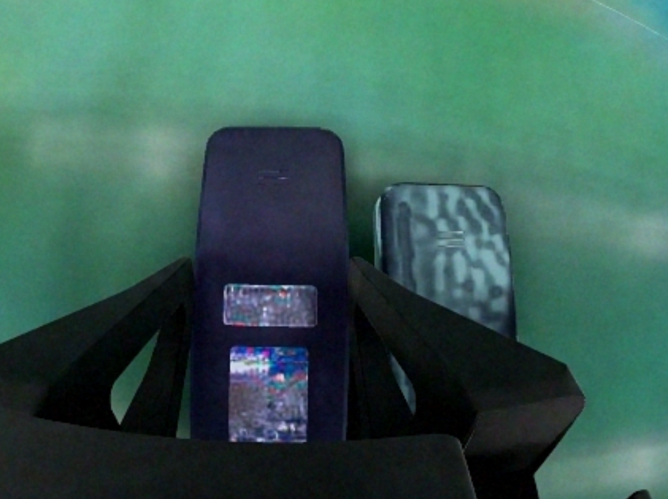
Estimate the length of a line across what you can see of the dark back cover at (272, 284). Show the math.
Physical size ≈ 4.6 cm
Opposite edges: (195, 284), (347, 284)
Size in pixels = 347 - 195 = 152 px
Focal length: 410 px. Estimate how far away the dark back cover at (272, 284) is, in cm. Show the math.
Distance = focal length · physical size / size in pixels = 410 · 4.6 / 152 = 12.4 cm
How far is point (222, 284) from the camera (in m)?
0.121
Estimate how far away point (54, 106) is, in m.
0.158
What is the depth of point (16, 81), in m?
0.163
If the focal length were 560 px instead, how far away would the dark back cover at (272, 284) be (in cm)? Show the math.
Distance = focal length · physical size / size in pixels = 560 · 4.6 / 152 = 16.9 cm
